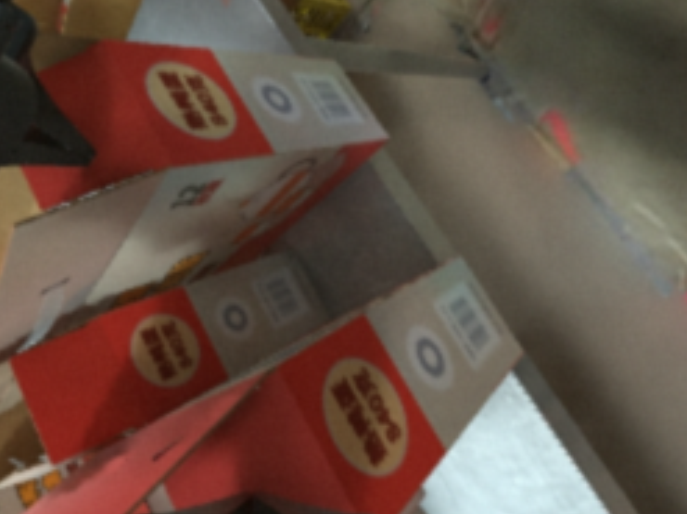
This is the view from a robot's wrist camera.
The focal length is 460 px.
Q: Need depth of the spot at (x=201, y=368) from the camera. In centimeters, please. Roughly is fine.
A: Maybe 34 centimeters.
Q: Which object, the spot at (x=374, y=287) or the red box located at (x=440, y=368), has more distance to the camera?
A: The spot at (x=374, y=287) sits farther back.
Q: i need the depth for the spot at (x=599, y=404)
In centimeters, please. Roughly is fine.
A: Maybe 116 centimeters.
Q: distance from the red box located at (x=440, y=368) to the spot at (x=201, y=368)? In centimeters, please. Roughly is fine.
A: My estimate is 17 centimeters.
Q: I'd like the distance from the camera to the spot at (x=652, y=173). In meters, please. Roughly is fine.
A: It's about 1.00 meters away.
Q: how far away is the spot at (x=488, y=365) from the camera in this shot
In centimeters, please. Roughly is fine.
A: It's 34 centimeters away.
